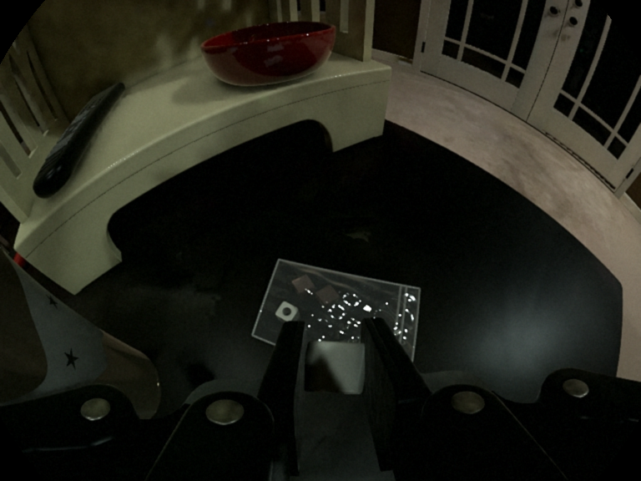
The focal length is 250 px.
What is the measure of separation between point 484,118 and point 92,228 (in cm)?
184.1

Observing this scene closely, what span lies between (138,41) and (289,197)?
1.133ft

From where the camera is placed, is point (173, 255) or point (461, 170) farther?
point (461, 170)

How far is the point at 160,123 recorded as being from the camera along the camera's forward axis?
163mm

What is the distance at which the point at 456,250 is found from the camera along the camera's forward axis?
0.651 ft

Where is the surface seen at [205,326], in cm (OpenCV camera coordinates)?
(-8.5, 6.3, 16.6)

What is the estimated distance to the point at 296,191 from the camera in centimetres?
23.9

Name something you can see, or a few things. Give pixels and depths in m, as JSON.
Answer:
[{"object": "red bowl", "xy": [280, 54], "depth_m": 0.150}, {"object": "black remote", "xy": [68, 156], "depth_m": 0.127}, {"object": "small white cube", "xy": [349, 357], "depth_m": 0.061}]

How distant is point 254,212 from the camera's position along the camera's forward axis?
0.225 metres

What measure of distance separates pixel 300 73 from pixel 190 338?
22.6 centimetres

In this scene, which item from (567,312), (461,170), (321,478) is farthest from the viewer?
(461,170)

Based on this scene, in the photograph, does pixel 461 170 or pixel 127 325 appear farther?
pixel 461 170

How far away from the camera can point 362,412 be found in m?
0.133

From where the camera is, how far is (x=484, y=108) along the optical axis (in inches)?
52.82

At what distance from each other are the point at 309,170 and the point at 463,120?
1422 mm

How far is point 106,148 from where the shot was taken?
15.3cm

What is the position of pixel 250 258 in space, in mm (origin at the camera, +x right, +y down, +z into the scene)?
(-56, 15, 198)

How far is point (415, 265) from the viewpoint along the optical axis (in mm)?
192
